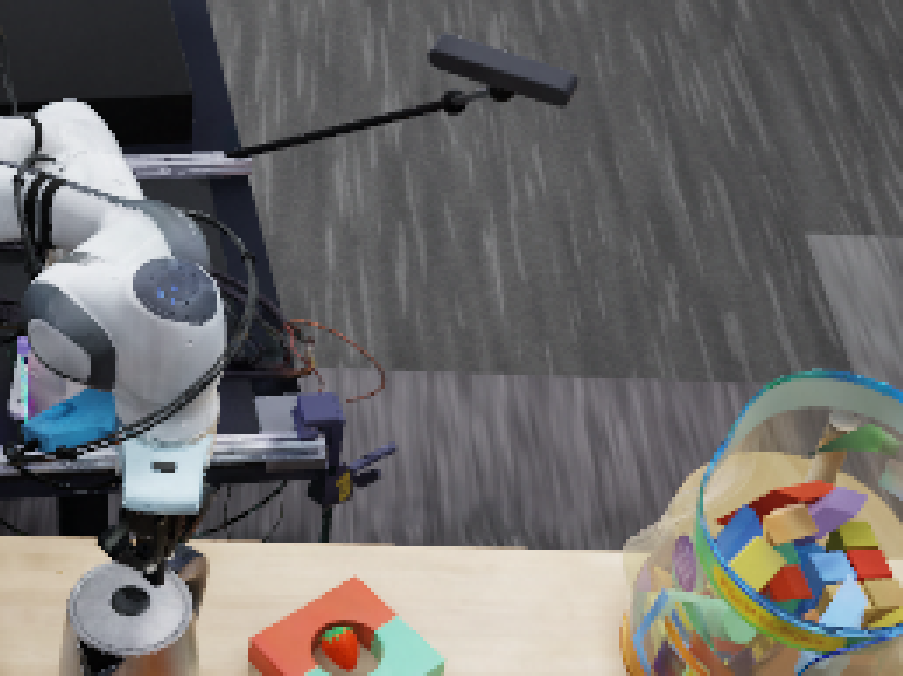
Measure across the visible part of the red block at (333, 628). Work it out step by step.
Real span ≈ 15.4 cm
Edge pixels: (262, 672), (381, 600)
Span in the image = √((381 − 262)² + (672 − 600)²) = 139 px
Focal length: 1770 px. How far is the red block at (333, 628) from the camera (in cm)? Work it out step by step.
Depth = focal length × real span / span in the image = 1770 × 15.4 / 139 = 196.1 cm
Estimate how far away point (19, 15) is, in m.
2.725
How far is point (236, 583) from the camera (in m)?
1.976
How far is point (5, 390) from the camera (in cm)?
222.9
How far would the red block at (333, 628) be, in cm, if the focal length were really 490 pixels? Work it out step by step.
Depth = focal length × real span / span in the image = 490 × 15.4 / 139 = 54.3 cm
